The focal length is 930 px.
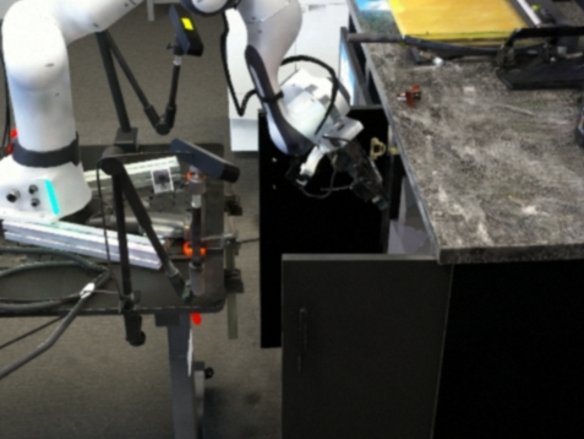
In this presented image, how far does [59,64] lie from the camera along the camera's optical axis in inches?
63.20

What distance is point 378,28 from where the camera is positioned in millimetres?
2486

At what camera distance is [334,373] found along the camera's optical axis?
1849mm

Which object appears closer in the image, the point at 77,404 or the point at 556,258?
the point at 556,258

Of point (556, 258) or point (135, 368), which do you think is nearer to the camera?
point (556, 258)

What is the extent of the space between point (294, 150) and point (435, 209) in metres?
0.321

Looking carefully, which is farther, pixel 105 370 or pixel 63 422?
pixel 105 370

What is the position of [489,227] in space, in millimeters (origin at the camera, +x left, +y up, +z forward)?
(-359, -14, 1714)

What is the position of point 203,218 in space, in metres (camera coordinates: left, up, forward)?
(0.179, 0.001, 1.893)

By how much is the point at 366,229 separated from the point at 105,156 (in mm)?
1044

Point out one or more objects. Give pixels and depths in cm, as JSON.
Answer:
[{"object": "black desk accessory", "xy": [576, 66], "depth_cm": 223.9}, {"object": "yellow paper cutter", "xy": [458, 33], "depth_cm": 230.2}]

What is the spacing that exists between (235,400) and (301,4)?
4.661 ft

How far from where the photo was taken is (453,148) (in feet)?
6.409

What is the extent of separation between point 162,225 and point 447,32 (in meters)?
0.951

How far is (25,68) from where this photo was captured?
1.582 meters

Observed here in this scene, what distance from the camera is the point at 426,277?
5.644 feet

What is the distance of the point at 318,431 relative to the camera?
193.8 cm

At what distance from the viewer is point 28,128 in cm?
172.8
